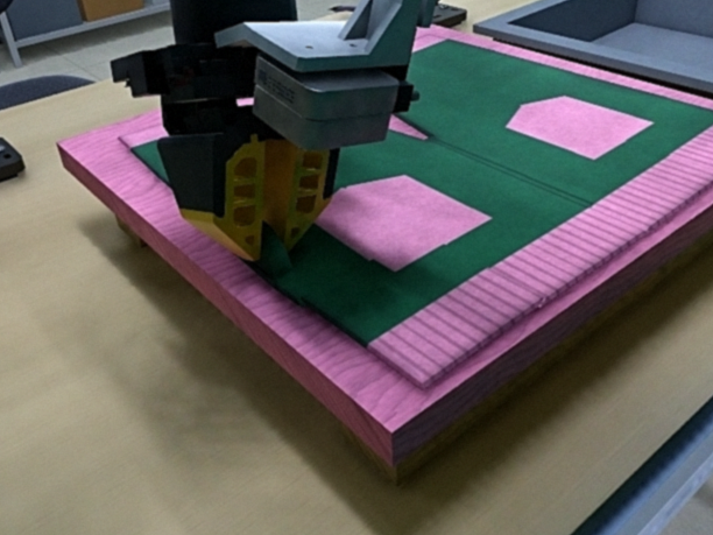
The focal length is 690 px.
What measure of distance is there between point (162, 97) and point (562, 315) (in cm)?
21.0

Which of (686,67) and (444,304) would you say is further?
(686,67)

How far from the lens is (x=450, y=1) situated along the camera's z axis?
0.955m

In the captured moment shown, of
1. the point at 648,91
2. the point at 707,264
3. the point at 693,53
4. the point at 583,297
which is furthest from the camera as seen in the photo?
the point at 693,53

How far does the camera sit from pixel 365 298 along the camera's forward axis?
312mm

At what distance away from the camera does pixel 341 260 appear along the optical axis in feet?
1.105

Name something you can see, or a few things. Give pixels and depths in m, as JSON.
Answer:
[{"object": "short trousers", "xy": [416, 255], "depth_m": 0.337}, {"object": "board", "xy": [355, 378], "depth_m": 0.279}]

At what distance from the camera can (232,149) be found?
29.0cm

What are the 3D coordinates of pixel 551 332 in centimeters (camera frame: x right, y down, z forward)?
(8.6, 2.9, 30.8)

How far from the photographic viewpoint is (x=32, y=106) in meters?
0.718

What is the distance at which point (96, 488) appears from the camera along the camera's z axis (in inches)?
12.84

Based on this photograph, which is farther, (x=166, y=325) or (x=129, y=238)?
(x=129, y=238)

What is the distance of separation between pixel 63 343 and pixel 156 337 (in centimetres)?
5.6

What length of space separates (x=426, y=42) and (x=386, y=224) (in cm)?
29.2

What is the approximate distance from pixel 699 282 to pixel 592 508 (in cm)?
18.9

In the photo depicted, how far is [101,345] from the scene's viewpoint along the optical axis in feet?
1.337

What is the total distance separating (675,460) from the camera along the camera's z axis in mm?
349

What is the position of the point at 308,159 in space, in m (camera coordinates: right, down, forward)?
(-0.023, -0.052, 0.332)
